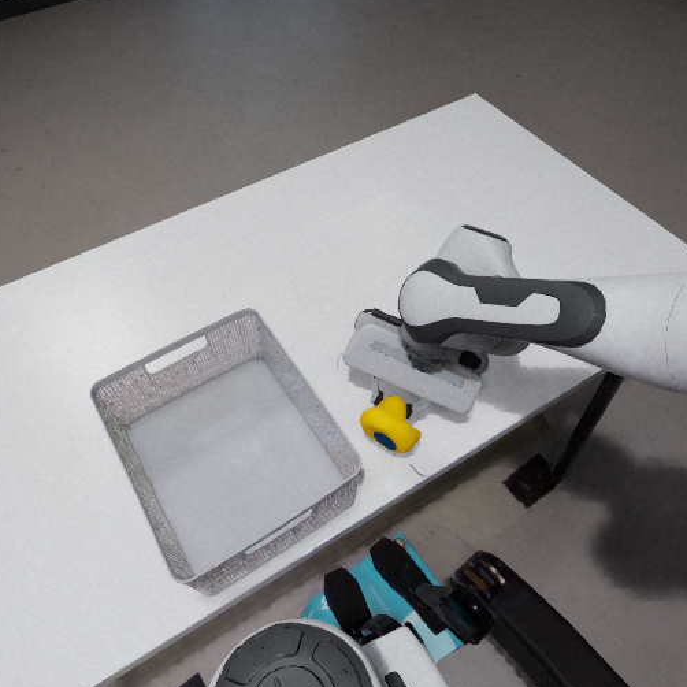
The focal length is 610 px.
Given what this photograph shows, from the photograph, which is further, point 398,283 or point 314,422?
point 398,283

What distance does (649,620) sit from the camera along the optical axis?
1.486 meters

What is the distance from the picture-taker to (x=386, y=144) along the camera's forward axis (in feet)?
4.651

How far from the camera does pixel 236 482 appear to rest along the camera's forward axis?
0.920 meters

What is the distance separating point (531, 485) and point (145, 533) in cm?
116.2

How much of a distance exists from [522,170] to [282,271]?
1.940 feet

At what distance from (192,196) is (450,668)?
1.945 m

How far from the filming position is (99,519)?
2.943ft

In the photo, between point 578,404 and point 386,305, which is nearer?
point 386,305

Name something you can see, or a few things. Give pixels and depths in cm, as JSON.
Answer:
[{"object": "grey container", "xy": [193, 444], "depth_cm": 96.2}, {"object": "yellow duck toy", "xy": [393, 422], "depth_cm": 85.7}]

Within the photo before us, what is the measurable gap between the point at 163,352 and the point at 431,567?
999 mm

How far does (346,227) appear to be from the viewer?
1253 millimetres

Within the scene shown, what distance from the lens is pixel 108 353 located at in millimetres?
1079

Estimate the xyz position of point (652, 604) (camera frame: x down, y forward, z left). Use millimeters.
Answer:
(646, 1508, -765)

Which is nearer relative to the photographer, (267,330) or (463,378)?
(463,378)

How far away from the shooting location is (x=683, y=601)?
59.42 inches

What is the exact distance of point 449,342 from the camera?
2.286 feet

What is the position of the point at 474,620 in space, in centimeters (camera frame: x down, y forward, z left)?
(45.8, 100.5, -21.6)
